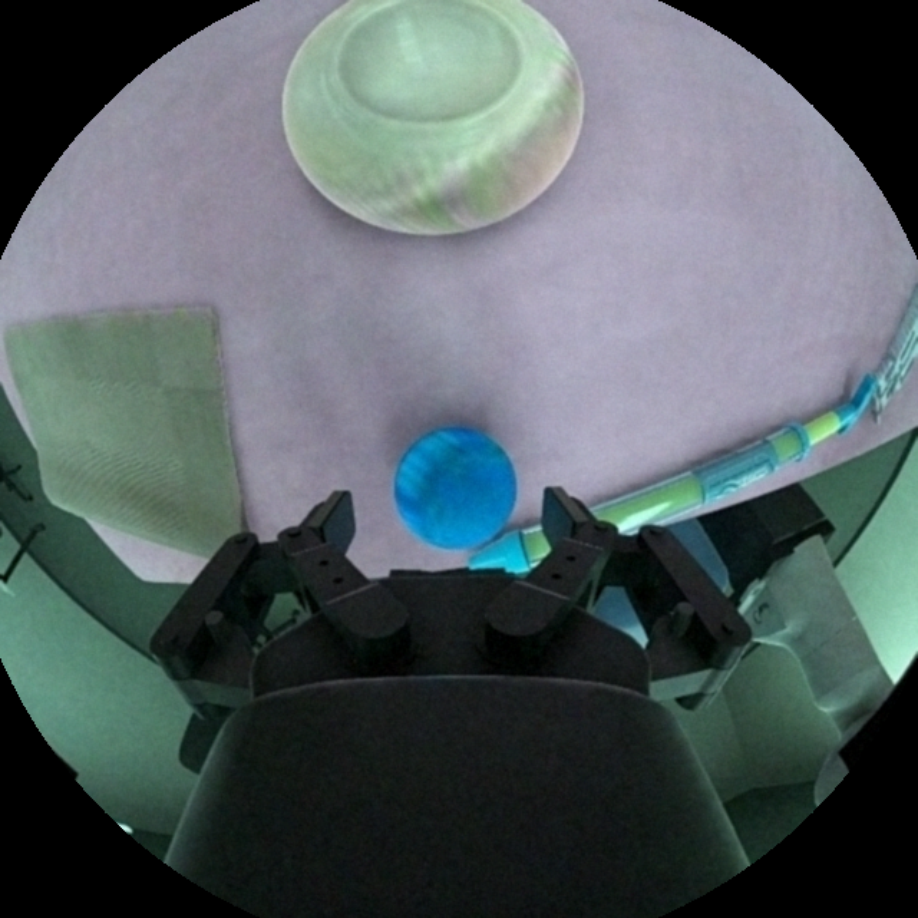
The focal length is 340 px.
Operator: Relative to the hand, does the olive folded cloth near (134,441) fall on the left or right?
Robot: Left
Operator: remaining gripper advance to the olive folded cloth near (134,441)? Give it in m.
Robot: About 0.041 m
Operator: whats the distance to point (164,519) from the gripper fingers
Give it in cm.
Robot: About 25.2 cm
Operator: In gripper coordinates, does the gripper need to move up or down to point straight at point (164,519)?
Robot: Down
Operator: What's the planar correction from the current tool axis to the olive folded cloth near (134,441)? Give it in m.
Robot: Left 0.240 m and up 0.026 m
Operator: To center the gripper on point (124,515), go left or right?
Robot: Left
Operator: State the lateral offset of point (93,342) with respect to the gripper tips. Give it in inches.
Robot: Left 9.6 in
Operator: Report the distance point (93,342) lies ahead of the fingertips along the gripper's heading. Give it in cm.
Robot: About 1.2 cm
